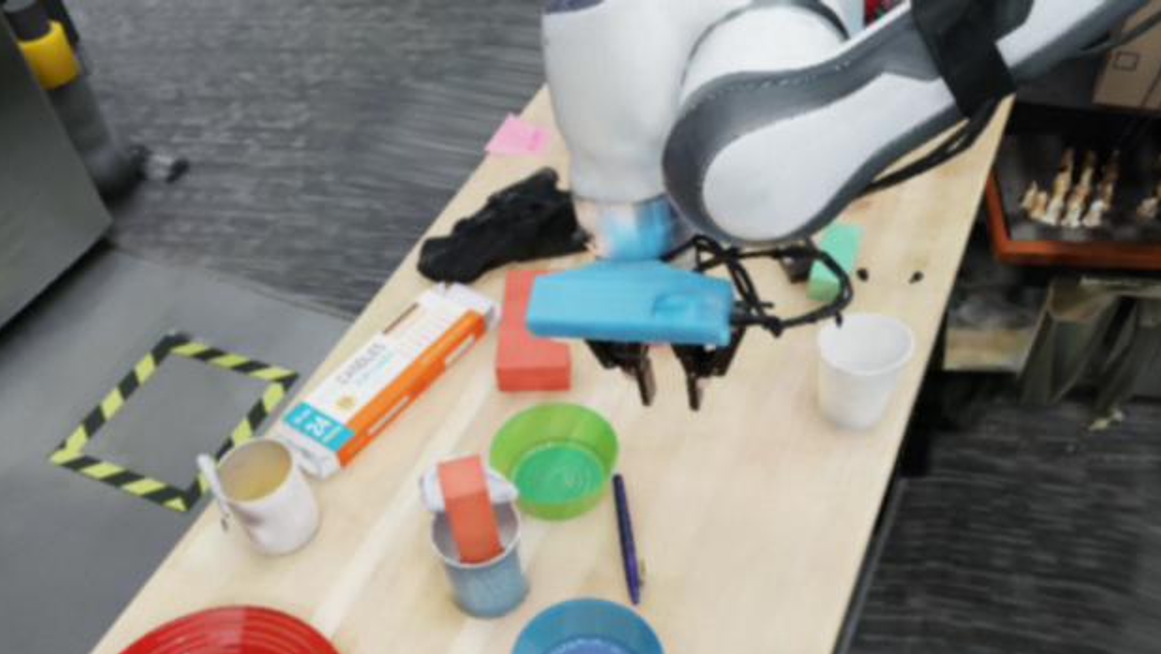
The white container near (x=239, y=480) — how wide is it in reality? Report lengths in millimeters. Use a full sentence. The width across the white container near (x=239, y=480) works out to 84 millimeters.
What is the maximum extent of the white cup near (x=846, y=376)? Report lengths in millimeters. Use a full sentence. Measured along its longest side, the white cup near (x=846, y=376) is about 106 millimeters.
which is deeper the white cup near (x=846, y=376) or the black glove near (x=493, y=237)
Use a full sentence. Measured from the camera, the farther of the white cup near (x=846, y=376) and the black glove near (x=493, y=237) is the black glove.
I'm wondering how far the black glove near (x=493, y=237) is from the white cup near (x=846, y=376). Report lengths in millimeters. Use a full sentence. Going straight from the white cup near (x=846, y=376) to the black glove near (x=493, y=237) covers 443 millimeters.
